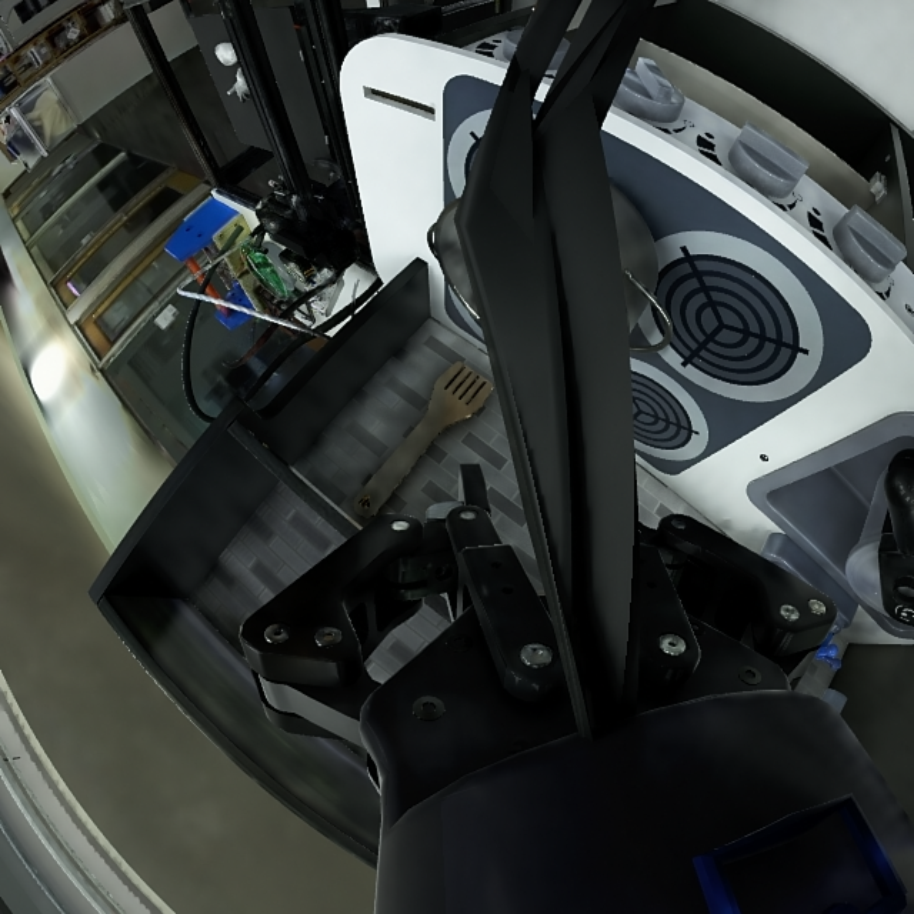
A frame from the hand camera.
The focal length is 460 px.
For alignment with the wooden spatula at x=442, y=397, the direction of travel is left.
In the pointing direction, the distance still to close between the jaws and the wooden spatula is 24.4 cm.
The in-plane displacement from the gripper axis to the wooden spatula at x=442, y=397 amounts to 3.1 cm left and 2.6 cm down.
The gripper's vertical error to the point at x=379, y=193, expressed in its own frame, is 15.1 cm up.
